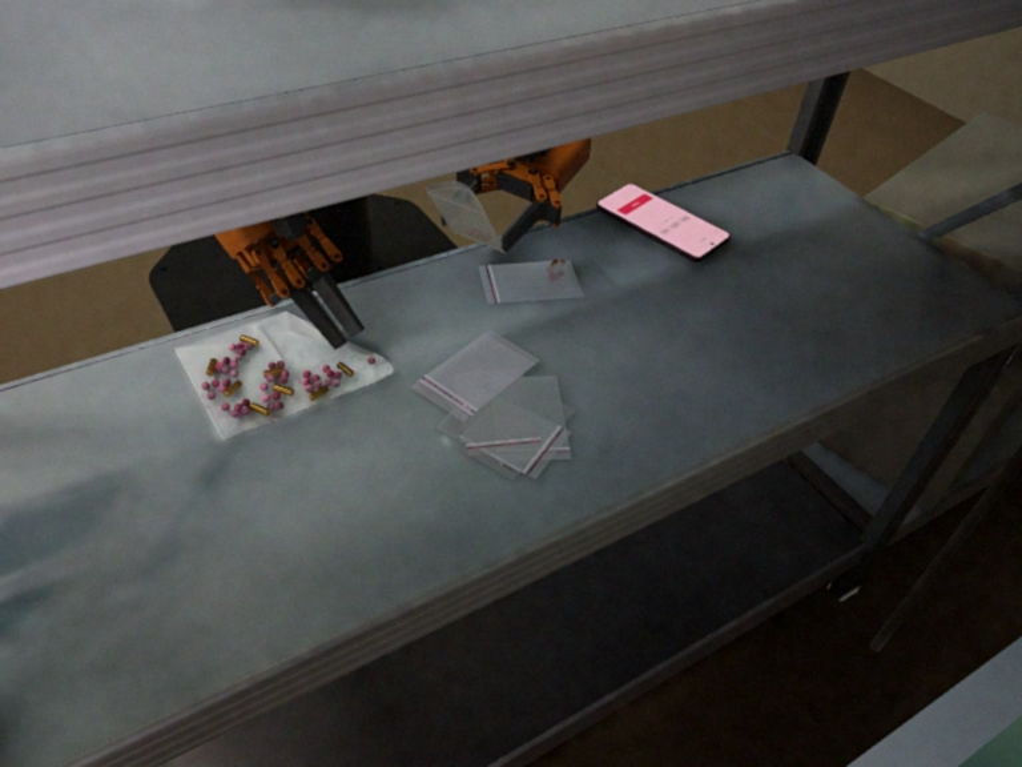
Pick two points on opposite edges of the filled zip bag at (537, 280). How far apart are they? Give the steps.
Actual size ≈ 10.4 cm
Edge pixels: (483, 284), (575, 278)
Size in the image = sqrt((575 - 483)^2 + (284 - 278)^2) = 92 px
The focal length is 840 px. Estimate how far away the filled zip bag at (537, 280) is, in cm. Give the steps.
Depth = focal length * actual size / size in the image = 840 * 10.4 / 92 = 95.0 cm
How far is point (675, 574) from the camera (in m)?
1.253
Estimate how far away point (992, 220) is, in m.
1.165
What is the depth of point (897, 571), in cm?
146.7
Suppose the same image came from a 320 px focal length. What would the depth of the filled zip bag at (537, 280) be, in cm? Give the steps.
Depth = focal length * actual size / size in the image = 320 * 10.4 / 92 = 36.2 cm
